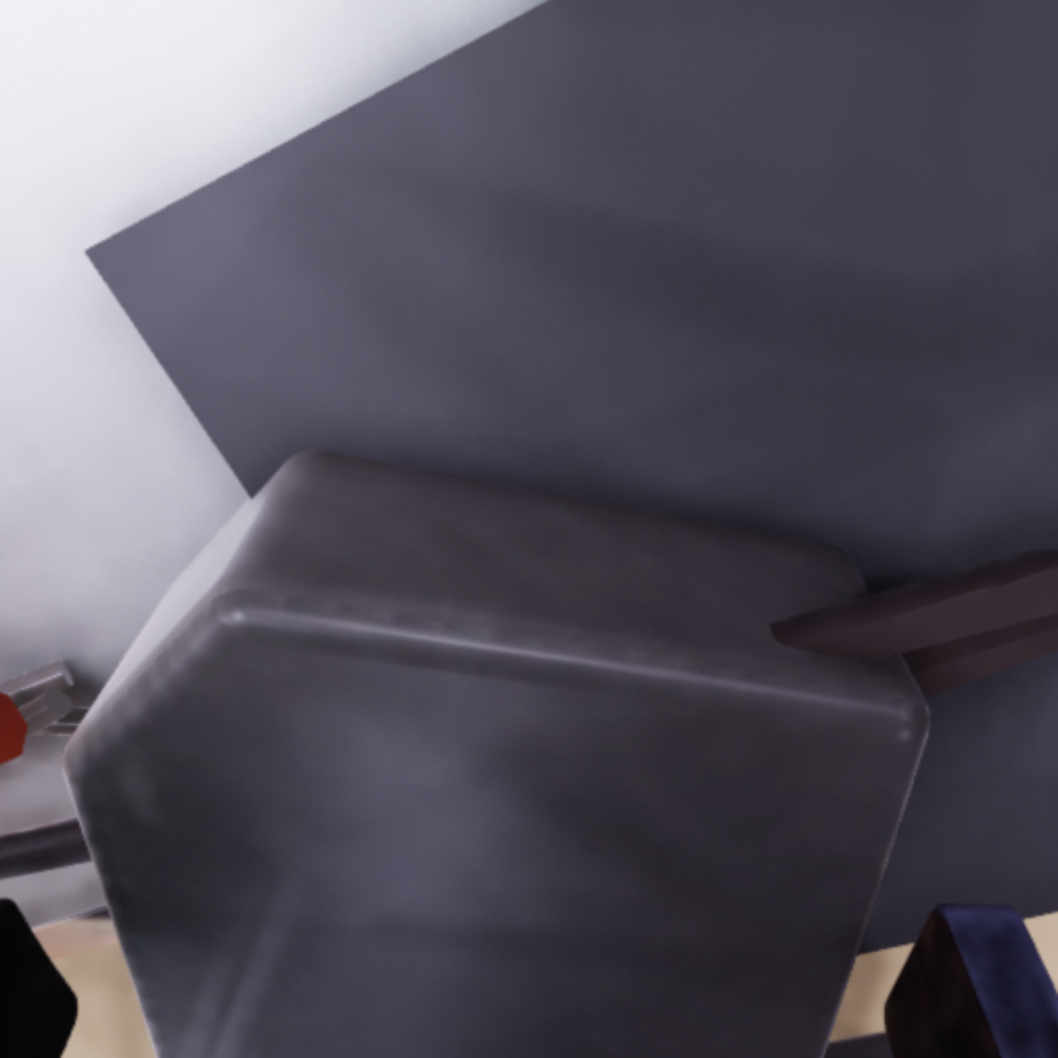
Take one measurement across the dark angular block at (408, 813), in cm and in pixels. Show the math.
Physical span ~ 7.2 cm
Edges: (77, 729), (865, 929)
Span in the image = sqrt((865 - 77)**2 + (929 - 729)**2) = 813 px
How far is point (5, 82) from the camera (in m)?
0.072
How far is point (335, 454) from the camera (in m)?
0.081
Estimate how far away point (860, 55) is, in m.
0.062
